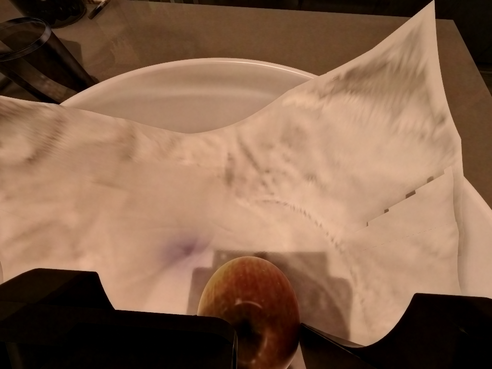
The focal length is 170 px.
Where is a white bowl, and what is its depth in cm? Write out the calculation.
Location: (185, 86)
Edges: (74, 108), (297, 85)
Size in pixels = sqrt((297 - 74)^2 + (108 - 85)^2) = 224 px
Real size ≈ 13.7 cm
Distance = focal length * real size / size in pixels = 170 * 13.7 / 224 = 10.4 cm
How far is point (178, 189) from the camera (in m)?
0.159
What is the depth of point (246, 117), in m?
0.118
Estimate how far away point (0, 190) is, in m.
0.107
